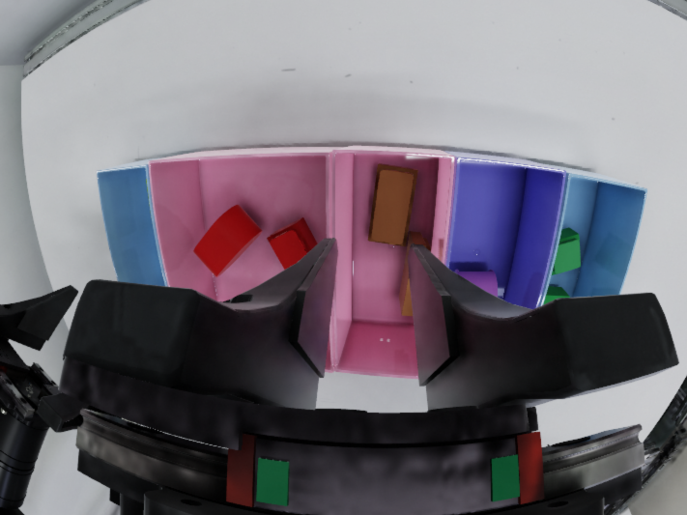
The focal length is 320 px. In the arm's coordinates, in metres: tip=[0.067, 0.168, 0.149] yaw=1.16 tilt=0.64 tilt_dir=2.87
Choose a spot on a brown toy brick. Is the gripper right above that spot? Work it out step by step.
Brown toy brick: at (384, 213)
Going straight down, the gripper lands at: (387, 193)
Error right in the image ≈ -0.002 m
Error up in the image ≈ -0.016 m
Image right, in the arm's axes = (cos(yaw), sin(yaw)) = (cos(1.16), sin(1.16)) = (0.399, 0.917)
Image up, in the arm's axes = (-sin(yaw), cos(yaw)) = (-0.917, 0.399)
Move = error right × image right + error up × image up = -0.002 × (0.399, 0.917) + (-0.016) × (-0.917, 0.399) = (0.014, -0.008) m
Target = tip + move = (0.067, 0.168) + (0.014, -0.008) = (0.081, 0.160) m
Distance to move = √(0.014² + (-0.008)²) = 0.016 m
Lined up (within 0.02 m)? 0.016 < 0.02, so yes
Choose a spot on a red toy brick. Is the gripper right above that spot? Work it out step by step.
Red toy brick: at (232, 229)
Going straight down, the gripper lands at: (387, 193)
Error right in the image ≈ -0.122 m
Error up in the image ≈ -0.026 m
Image right, in the arm's axes = (cos(yaw), sin(yaw)) = (cos(1.16), sin(1.16)) = (0.399, 0.917)
Image up, in the arm's axes = (-sin(yaw), cos(yaw)) = (-0.917, 0.399)
Move = error right × image right + error up × image up = -0.122 × (0.399, 0.917) + (-0.026) × (-0.917, 0.399) = (-0.025, -0.122) m
Target = tip + move = (0.067, 0.168) + (-0.025, -0.122) = (0.042, 0.046) m
Distance to move = √((-0.025)² + (-0.122)²) = 0.125 m
Lined up (within 0.02 m)? 0.125 ≥ 0.02, so no
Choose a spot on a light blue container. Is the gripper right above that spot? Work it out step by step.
Light blue container: at (117, 196)
Going straight down, the gripper lands at: (387, 193)
Error right in the image ≈ -0.254 m
Error up in the image ≈ 0.007 m
Image right, in the arm's axes = (cos(yaw), sin(yaw)) = (cos(1.16), sin(1.16)) = (0.399, 0.917)
Image up, in the arm's axes = (-sin(yaw), cos(yaw)) = (-0.917, 0.399)
Move = error right × image right + error up × image up = -0.254 × (0.399, 0.917) + 0.007 × (-0.917, 0.399) = (-0.108, -0.230) m
Target = tip + move = (0.067, 0.168) + (-0.108, -0.230) = (-0.041, -0.062) m
Distance to move = √((-0.108)² + (-0.230)²) = 0.254 m
Lined up (within 0.02 m)? 0.254 ≥ 0.02, so no
